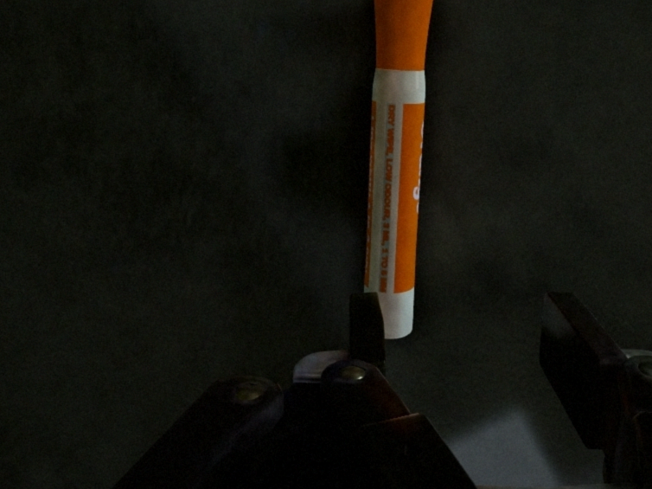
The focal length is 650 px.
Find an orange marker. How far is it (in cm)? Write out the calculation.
Position in the image: (397, 185)
Opposite edges: (387, 339), (399, 70)
Size in pixels = √((399 − 387)² + (339 − 70)²) = 269 px
Real size ≈ 9.1 cm
Distance from the camera = focal length × real size / size in pixels = 650 × 9.1 / 269 = 22.0 cm
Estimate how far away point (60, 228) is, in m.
0.23
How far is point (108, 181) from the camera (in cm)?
22.2
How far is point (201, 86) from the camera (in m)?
0.21
